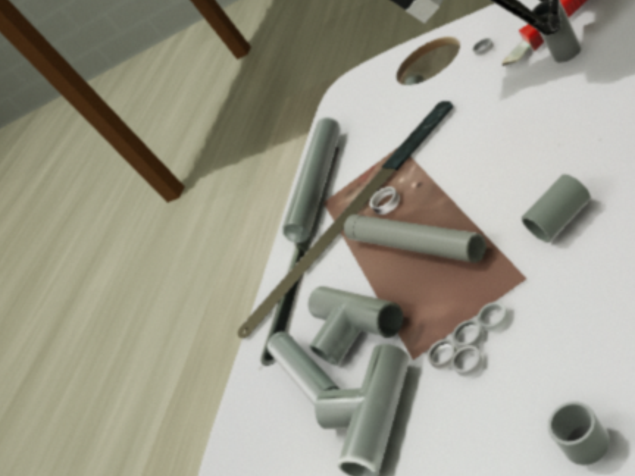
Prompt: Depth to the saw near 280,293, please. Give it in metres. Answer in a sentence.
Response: The camera sees the saw near 280,293 at a depth of 0.673 m.

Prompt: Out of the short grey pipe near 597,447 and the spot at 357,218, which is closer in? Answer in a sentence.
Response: The short grey pipe near 597,447 and the spot at 357,218 differ in depth, and the closer of them is the short grey pipe near 597,447.

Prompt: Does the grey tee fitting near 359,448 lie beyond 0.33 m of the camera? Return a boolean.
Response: True

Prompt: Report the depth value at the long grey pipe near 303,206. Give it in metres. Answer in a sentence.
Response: The estimated depth of the long grey pipe near 303,206 from the camera is 0.710 m.

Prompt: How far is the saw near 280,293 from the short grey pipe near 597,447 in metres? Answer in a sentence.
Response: Measured point to point, the saw near 280,293 and the short grey pipe near 597,447 are 0.332 m apart.

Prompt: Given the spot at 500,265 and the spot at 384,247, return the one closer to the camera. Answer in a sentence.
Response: In the depth comparison of the spot at 500,265 and the spot at 384,247, the closer one is the spot at 500,265.

